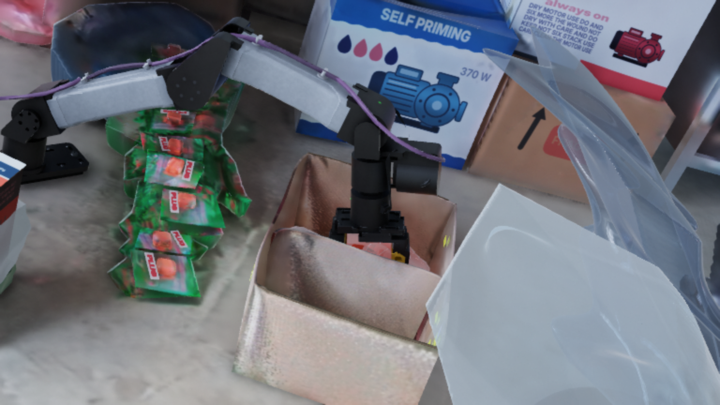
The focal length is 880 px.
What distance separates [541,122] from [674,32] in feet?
1.03

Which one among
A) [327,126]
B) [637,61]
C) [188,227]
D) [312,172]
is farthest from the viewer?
[637,61]

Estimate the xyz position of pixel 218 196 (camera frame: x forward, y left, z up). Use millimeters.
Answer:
(1454, 233, 10)

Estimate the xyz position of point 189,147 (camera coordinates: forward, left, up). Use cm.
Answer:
(141.0, 27.2, 8.8)

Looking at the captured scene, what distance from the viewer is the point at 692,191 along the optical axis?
2.15 meters

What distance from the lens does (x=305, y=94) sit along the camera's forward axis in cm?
119.6

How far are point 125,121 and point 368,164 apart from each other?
0.50 metres

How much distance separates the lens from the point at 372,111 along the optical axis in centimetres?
118.9

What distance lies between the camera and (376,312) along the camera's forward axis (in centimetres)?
130.5

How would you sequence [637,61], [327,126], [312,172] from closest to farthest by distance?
1. [327,126]
2. [312,172]
3. [637,61]

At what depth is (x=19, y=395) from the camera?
104.0 centimetres

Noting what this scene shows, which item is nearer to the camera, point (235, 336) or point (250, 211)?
point (235, 336)

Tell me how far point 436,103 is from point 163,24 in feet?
1.79

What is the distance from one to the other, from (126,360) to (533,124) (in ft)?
3.28

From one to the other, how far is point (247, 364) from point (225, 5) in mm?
837

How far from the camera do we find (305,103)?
1203mm

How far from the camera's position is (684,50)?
177.4 cm

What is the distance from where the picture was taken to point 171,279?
1.25 meters

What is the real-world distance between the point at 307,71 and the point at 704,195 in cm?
132.9

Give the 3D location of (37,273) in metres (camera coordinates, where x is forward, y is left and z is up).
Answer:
(1.213, 0.445, -0.097)

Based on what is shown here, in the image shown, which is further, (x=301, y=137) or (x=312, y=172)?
(x=301, y=137)

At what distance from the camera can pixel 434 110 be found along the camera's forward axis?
176.5cm

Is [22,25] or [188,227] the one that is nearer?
[188,227]
